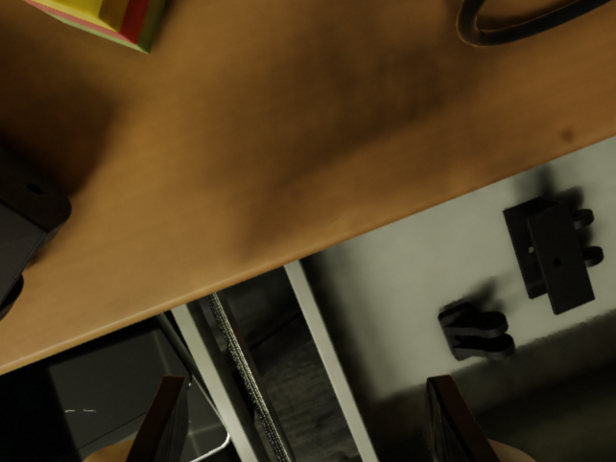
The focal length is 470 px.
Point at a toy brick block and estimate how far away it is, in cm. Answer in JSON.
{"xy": [154, 10], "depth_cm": 15.7}
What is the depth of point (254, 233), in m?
0.186
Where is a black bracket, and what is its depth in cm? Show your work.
Location: (553, 236)
Edges: (543, 196), (576, 306)
Apparent size = sqrt((576 - 543)^2 + (306 - 196)^2) = 115 px
Real size: about 8.2 cm
Distance = focal length * real size / apparent size = 470 * 8.2 / 115 = 33.5 cm
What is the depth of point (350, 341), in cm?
36.7
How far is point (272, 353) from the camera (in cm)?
111.6
